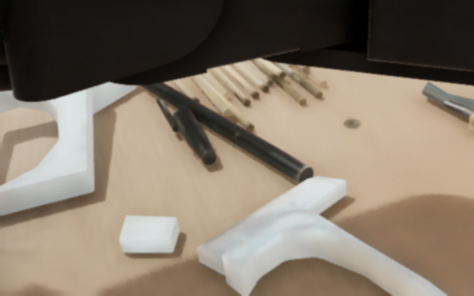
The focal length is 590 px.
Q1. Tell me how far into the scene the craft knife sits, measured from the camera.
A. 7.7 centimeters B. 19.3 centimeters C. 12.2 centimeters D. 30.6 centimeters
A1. D. 30.6 centimeters

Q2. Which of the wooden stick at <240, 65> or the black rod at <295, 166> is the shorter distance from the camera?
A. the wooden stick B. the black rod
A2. B. the black rod

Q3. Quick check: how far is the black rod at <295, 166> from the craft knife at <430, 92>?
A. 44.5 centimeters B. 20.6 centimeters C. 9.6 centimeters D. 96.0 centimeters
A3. C. 9.6 centimeters

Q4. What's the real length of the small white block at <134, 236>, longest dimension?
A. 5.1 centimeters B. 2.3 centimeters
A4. B. 2.3 centimeters

